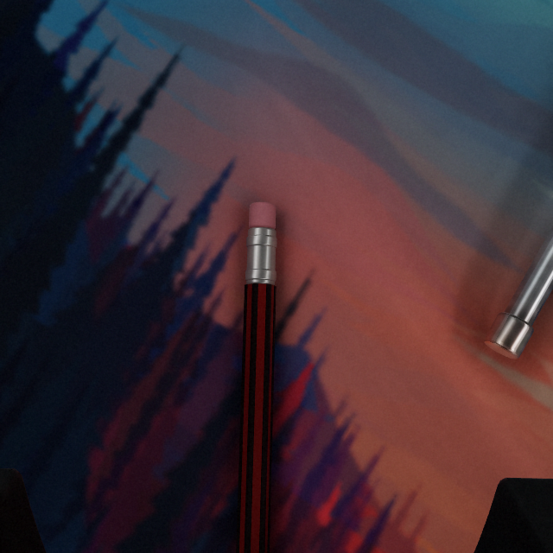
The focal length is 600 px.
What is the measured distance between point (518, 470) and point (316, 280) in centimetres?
7.1

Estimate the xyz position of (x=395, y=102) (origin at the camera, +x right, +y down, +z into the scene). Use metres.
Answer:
(0.034, -0.049, 0.171)

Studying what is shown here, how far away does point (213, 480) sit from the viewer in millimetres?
157

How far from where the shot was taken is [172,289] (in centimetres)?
16.4

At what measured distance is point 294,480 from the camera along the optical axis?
0.158m

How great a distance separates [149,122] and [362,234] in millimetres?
67

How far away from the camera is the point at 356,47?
0.173m

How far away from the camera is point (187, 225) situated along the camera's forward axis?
16.6cm

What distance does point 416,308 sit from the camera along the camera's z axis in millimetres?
159

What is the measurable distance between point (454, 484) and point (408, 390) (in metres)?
0.027

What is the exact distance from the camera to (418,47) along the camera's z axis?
0.173 metres

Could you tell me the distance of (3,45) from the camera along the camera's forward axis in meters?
0.168

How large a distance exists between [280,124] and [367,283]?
5.0 cm

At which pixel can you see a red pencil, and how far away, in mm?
(259, 490), 151 mm

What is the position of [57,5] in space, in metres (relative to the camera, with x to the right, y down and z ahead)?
(-0.062, -0.077, 0.172)
